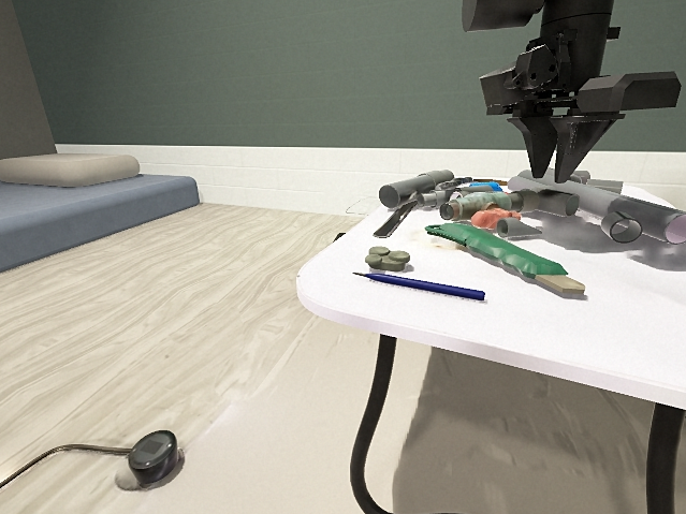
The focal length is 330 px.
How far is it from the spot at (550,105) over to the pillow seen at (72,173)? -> 170.8cm
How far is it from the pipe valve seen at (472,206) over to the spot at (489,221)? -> 3.3cm
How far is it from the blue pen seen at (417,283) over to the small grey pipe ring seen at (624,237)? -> 27.7cm
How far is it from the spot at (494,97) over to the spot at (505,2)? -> 8.0cm
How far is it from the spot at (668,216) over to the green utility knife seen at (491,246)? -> 20.8cm
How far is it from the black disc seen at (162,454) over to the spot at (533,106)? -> 60.3cm
